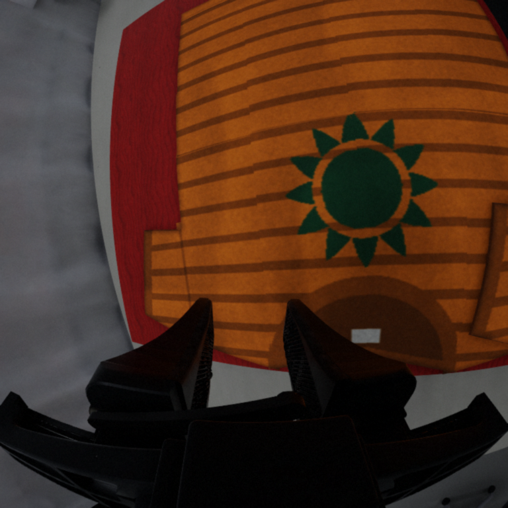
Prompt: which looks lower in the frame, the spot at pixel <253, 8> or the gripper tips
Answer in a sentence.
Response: In the frame, the gripper tips appear lower than the spot at pixel <253, 8>.

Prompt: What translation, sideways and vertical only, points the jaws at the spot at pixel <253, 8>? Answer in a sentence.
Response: Translate 0.6 centimetres right and 24.1 centimetres up.

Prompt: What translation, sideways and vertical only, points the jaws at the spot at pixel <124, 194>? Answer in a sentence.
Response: Translate 14.6 centimetres left and 4.2 centimetres up.

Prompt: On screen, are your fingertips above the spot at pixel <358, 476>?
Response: Yes.

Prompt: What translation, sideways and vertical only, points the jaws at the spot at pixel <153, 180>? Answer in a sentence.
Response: Translate 9.9 centimetres left and 5.5 centimetres up.

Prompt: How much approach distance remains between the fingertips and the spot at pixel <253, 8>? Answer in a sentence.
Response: It's 14.4 centimetres.

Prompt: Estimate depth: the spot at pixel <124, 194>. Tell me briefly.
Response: About 26.8 centimetres.

